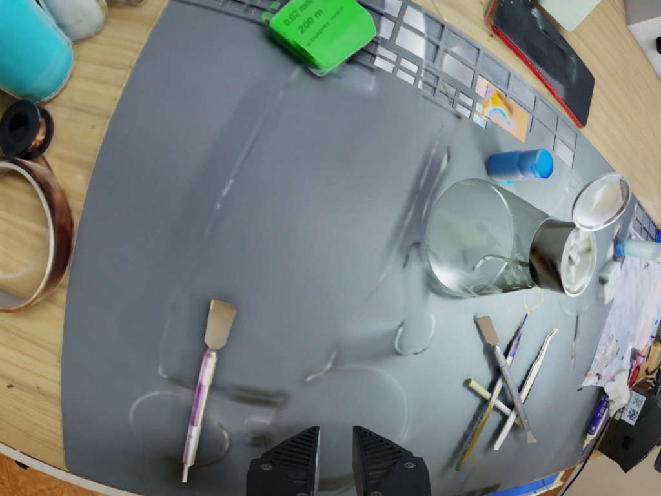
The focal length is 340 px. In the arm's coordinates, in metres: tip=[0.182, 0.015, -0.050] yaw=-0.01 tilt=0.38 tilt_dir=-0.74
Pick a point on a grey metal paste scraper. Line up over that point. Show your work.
Grey metal paste scraper: pixel (487, 322)
Going straight down, the gripper lands at: (320, 414)
Error right in the picture ≈ 0.122 m
Error up in the picture ≈ 0.051 m
Picture right, in the arm's axes = (cos(yaw), sin(yaw)) = (cos(-0.01), sin(-0.01)) = (1.000, -0.010)
Picture up, in the arm's axes = (-sin(yaw), cos(yaw)) = (0.010, 1.000)
Move = error right · picture right + error up · picture up = 0.122 · (1.000, -0.010) + 0.051 · (0.010, 1.000) = (0.123, 0.050) m
Goal = tip + move = (0.182, 0.015) + (0.123, 0.050) = (0.305, 0.065) m
Length of the move = √(0.123² + 0.050²) = 0.133 m
Lined up before moving (within 0.02 m)? 0.133 ≥ 0.02, so no
